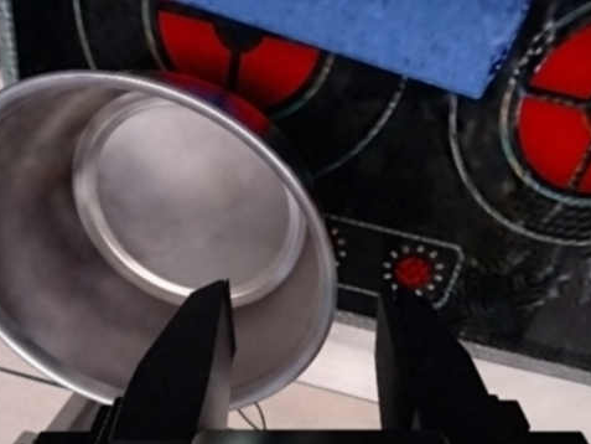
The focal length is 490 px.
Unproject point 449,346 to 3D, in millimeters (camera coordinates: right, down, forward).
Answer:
(30, 25, 95)

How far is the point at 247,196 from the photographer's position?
175 millimetres

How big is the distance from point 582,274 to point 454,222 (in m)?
0.049

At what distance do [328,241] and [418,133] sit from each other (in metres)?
0.057

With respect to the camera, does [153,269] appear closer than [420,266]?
No

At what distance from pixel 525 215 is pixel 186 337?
0.122 metres

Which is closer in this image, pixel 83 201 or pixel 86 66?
pixel 86 66

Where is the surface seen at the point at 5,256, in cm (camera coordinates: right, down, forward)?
(-9.7, 1.2, 16.3)

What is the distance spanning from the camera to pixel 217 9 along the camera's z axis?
14.6 centimetres

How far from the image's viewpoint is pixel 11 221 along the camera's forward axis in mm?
165

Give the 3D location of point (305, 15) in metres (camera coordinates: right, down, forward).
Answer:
(0.003, -0.059, 0.142)

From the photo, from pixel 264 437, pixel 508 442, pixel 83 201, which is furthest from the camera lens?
pixel 83 201

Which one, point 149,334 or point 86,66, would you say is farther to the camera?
point 149,334

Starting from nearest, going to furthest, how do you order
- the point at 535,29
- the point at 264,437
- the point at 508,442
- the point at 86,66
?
1. the point at 264,437
2. the point at 508,442
3. the point at 535,29
4. the point at 86,66

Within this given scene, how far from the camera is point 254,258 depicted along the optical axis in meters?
0.187

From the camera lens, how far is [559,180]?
0.507ft

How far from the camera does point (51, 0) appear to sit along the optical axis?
0.158m

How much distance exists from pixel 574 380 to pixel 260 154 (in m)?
0.159

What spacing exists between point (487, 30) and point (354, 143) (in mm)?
49

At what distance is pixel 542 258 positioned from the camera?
0.167 meters

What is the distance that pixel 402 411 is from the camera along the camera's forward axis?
89 millimetres

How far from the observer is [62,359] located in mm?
167

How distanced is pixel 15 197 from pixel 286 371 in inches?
4.23
